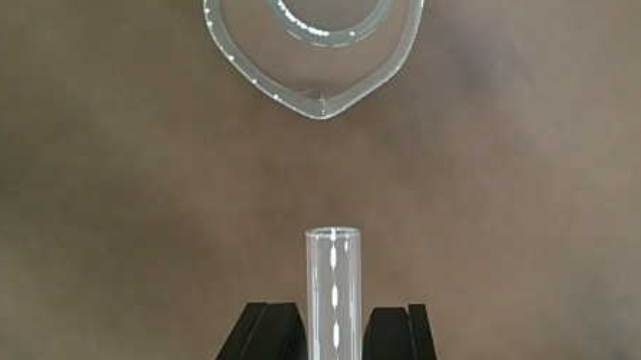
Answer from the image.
From the viewpoint of this photo, the glass beaker at x=304, y=9 is 311 millimetres away.
The z-distance from the camera to the spot at x=376, y=235 is 365 millimetres.
Looking through the camera, the spot at x=370, y=254 is about 370 millimetres away.
As far as I can tell, the spot at x=445, y=63 is 318 millimetres from the camera.
